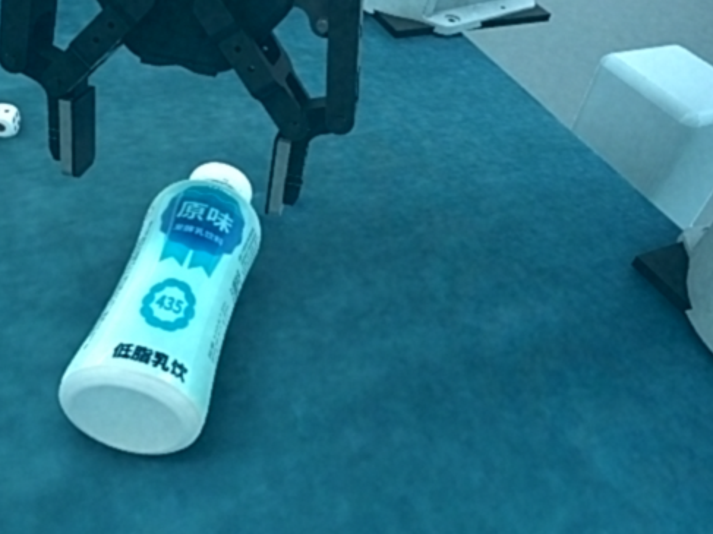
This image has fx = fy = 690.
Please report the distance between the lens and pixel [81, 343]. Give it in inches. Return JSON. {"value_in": 14.6}
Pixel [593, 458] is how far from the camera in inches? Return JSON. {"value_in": 14.8}
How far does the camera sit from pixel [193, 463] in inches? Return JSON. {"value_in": 13.3}
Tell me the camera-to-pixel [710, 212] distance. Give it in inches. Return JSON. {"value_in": 73.3}
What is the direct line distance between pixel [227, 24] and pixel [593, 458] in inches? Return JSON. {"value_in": 11.3}
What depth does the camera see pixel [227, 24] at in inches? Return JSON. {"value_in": 9.8}
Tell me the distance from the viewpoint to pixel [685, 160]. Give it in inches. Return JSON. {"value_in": 25.1}
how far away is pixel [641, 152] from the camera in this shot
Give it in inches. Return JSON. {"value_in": 25.5}
